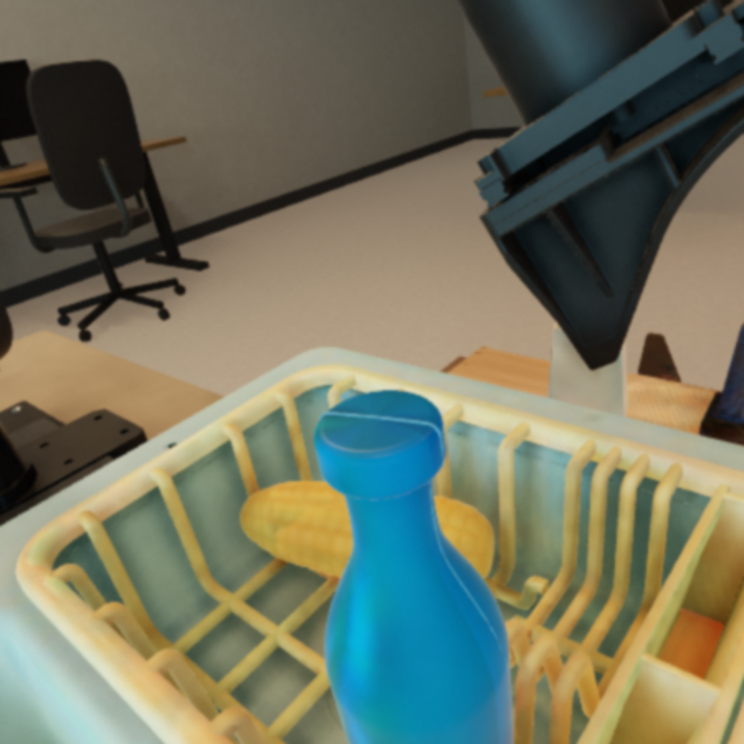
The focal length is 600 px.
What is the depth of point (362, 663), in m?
0.089
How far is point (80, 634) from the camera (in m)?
0.140
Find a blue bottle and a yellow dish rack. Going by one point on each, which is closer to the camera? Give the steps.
Blue bottle: pixel (405, 592), depth: about 8.5 cm
Yellow dish rack: pixel (723, 572), depth: about 15.5 cm
Compare the depths: 8.5 < 15.5
Closer: blue bottle
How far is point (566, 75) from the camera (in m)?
0.199
